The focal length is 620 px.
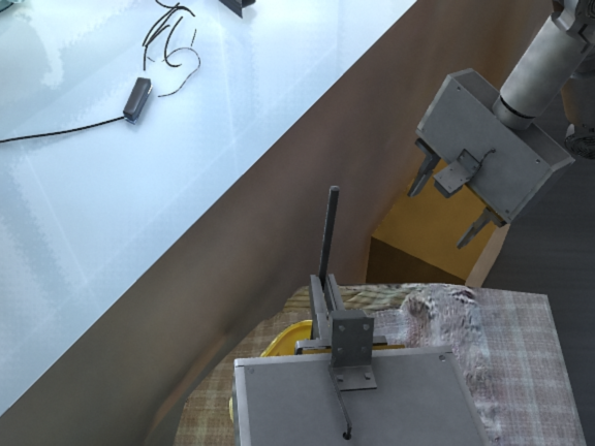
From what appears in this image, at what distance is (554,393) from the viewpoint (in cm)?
77.2

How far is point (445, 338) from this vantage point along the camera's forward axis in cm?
82.0

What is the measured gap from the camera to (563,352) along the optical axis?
5.398 ft

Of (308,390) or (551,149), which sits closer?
(308,390)

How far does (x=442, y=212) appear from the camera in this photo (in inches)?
56.39

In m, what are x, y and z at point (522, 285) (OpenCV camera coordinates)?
(0.660, 0.184, 1.790)

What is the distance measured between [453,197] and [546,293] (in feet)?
1.765

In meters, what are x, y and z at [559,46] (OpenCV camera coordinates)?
(0.235, -0.158, 0.545)

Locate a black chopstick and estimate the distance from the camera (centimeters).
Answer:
(324, 259), 47.2 centimeters

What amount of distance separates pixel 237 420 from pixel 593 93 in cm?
53.0

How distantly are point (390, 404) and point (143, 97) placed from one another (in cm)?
61.2

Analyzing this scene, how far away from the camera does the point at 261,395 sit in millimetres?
382

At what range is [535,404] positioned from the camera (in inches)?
30.05

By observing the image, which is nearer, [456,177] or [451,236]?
[456,177]

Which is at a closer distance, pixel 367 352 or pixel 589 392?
pixel 367 352

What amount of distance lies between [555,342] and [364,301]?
0.863 feet

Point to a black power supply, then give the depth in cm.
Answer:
(131,117), 82.5 cm

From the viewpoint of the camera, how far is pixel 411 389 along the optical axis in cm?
39.5

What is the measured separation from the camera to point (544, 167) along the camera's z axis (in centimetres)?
59.5
